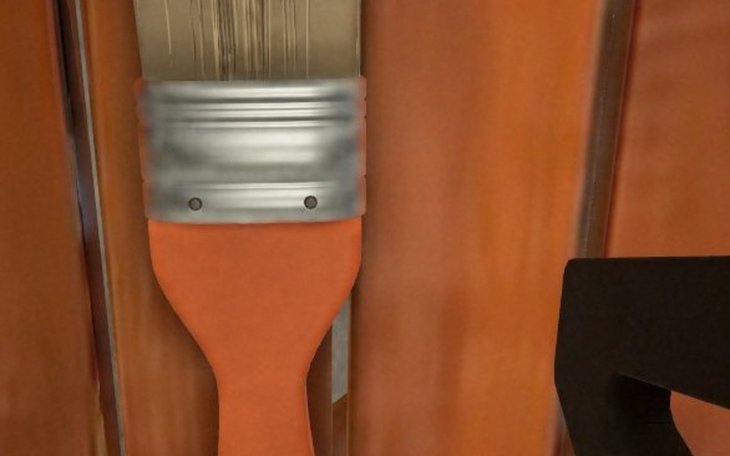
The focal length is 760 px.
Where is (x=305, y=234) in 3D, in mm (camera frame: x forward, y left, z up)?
(121, 9, -1)

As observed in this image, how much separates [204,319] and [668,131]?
0.276 ft

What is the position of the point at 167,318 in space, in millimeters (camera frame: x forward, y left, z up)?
(135, 36, -16)

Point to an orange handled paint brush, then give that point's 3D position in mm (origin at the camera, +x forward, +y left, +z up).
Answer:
(239, 25), at (111, 18, 30)

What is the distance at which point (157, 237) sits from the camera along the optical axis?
0.392 feet

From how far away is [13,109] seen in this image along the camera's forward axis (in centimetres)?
12.2

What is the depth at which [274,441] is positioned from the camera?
0.433ft

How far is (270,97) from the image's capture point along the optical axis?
0.11 metres

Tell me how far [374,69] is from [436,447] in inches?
2.88

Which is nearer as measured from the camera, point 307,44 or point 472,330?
point 307,44

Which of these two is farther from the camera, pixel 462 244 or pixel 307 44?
pixel 462 244

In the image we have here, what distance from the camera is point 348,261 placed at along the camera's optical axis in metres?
0.12

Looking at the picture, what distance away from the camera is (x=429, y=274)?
0.447ft

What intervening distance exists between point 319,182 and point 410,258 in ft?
0.08

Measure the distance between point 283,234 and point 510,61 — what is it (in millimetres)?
47

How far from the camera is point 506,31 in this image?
12.4 centimetres

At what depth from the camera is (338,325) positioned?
68.9cm
